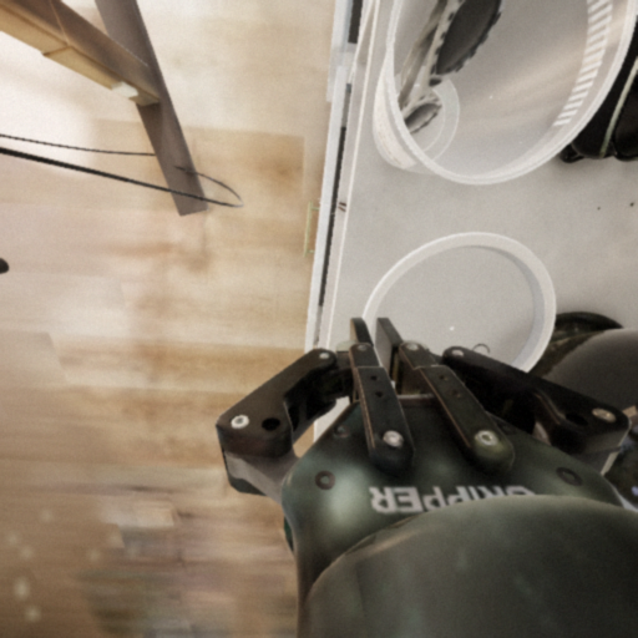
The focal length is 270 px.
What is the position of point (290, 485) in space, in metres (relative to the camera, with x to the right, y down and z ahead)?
(-0.007, 0.042, 0.068)

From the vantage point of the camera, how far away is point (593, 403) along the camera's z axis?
9.0cm

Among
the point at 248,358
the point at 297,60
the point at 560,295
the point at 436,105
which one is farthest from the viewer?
the point at 248,358

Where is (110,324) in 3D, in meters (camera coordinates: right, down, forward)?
(-0.770, 0.021, 1.006)

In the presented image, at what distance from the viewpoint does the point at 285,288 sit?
37.56 inches

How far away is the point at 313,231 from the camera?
2.882 feet

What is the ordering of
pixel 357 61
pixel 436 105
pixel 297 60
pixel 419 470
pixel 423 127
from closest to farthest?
pixel 419 470 → pixel 436 105 → pixel 423 127 → pixel 357 61 → pixel 297 60

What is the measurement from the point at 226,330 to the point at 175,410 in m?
0.464

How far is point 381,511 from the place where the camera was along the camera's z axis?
6.2 centimetres

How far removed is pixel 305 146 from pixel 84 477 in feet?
5.812

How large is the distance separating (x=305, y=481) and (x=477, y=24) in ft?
0.837

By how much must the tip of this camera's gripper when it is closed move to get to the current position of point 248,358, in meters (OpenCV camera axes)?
(-0.306, 0.146, 0.894)

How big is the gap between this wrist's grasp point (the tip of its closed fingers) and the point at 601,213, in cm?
31.4

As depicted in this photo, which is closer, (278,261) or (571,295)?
(571,295)

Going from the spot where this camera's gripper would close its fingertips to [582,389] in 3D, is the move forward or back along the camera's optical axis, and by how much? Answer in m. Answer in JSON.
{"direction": "forward", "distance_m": 0.052}

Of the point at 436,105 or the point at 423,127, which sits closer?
the point at 436,105

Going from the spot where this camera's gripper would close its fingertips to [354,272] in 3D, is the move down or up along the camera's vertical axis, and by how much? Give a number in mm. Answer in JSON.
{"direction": "up", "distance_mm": 61}

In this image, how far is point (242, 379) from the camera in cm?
110.5

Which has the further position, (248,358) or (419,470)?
(248,358)

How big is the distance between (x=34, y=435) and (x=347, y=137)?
1734 mm

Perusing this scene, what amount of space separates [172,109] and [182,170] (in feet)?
0.448

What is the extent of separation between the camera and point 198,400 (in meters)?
1.146

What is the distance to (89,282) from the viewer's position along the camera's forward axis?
3.091ft

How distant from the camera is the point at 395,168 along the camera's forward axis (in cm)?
27.0

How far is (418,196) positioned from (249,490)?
29.2 cm

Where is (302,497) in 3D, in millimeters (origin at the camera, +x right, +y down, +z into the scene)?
(-4, 43, 65)

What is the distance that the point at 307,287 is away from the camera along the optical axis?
952 millimetres
